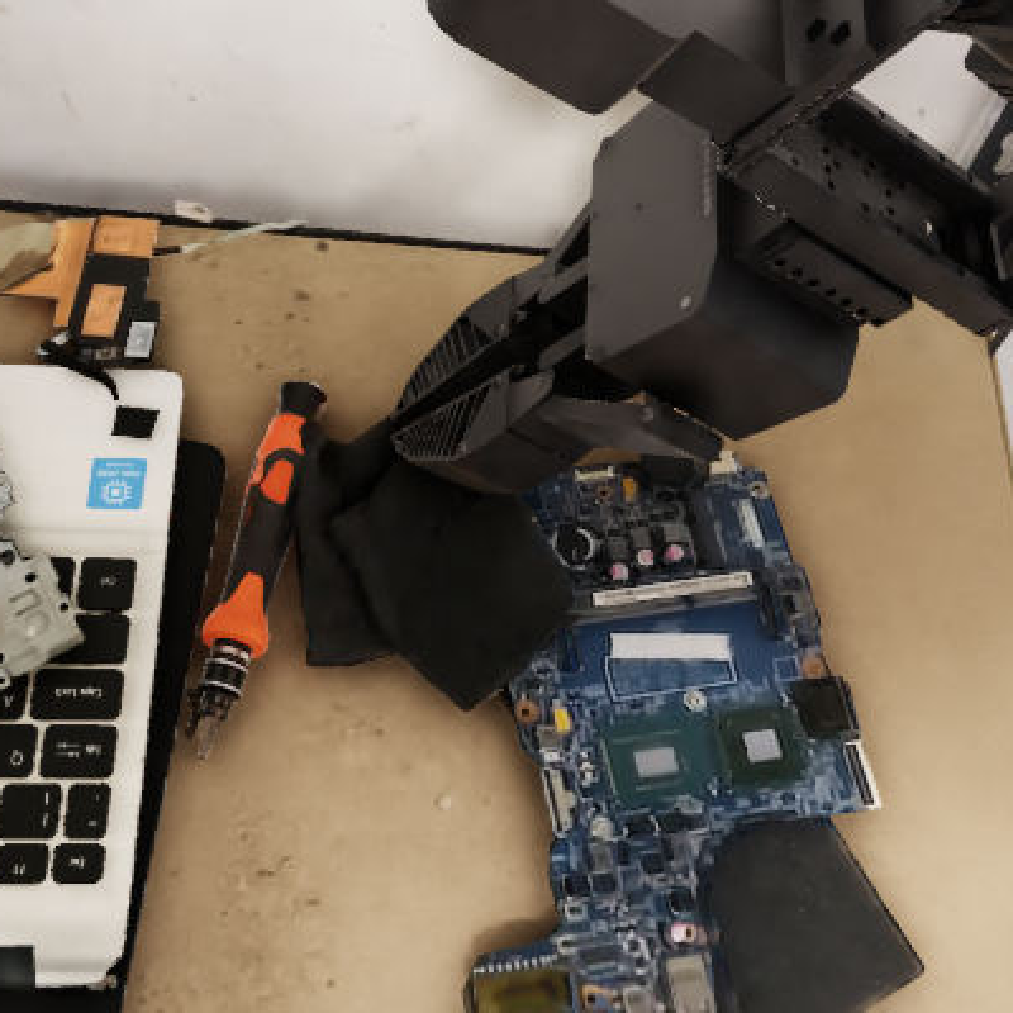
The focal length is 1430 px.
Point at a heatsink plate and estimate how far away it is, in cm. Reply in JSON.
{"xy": [105, 300], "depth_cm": 49.6}
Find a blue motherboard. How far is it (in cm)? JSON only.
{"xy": [690, 733], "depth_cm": 43.5}
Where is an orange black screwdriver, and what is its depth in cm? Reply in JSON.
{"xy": [267, 517], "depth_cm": 45.1}
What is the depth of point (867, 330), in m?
0.531
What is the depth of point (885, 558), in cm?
48.6
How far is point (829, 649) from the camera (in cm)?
46.8
